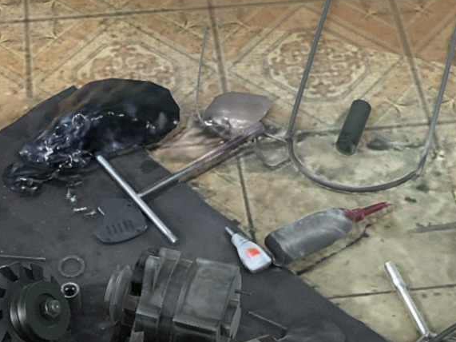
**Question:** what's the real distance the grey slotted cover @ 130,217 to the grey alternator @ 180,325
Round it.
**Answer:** Around 0.3 m.

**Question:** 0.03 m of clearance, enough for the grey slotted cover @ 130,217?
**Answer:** No.

